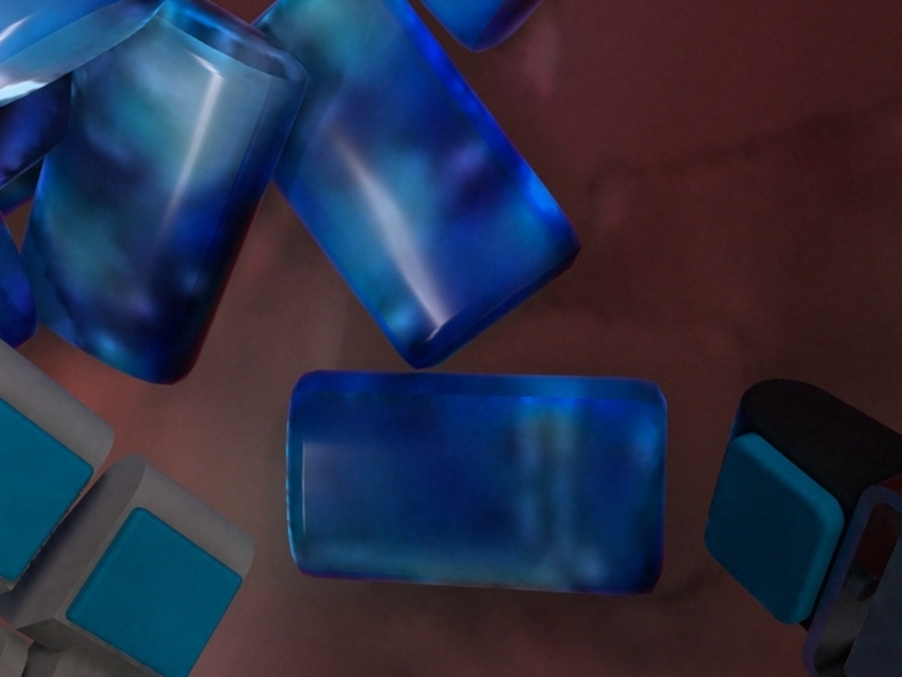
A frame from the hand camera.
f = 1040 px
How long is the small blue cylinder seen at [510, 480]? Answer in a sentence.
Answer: Measured end to end, the small blue cylinder seen at [510, 480] is approximately 2.4 inches.
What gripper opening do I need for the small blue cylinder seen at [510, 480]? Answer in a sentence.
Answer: Measured across, the small blue cylinder seen at [510, 480] comes to 1.4 inches.
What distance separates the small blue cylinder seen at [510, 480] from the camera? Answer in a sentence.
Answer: The z-distance from the camera to the small blue cylinder seen at [510, 480] is 6.6 inches.
